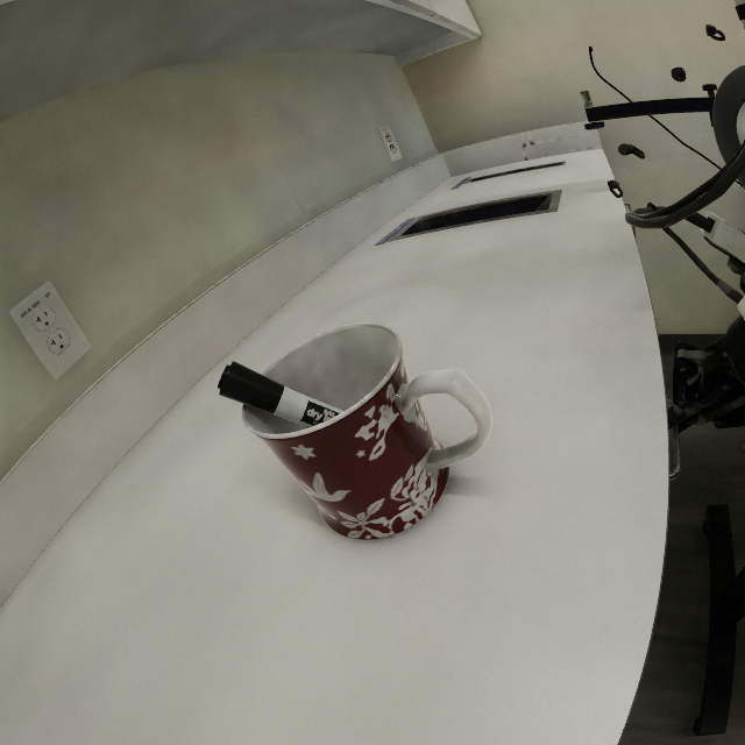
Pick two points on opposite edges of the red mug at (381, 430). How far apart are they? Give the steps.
Real span ≈ 12.6 cm
Edges: (306, 340), (438, 499)
Apparent span = √((438 − 306)² + (499 − 340)²) = 207 px
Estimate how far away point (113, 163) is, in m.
0.416
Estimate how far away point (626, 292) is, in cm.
29.0
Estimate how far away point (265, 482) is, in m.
0.284
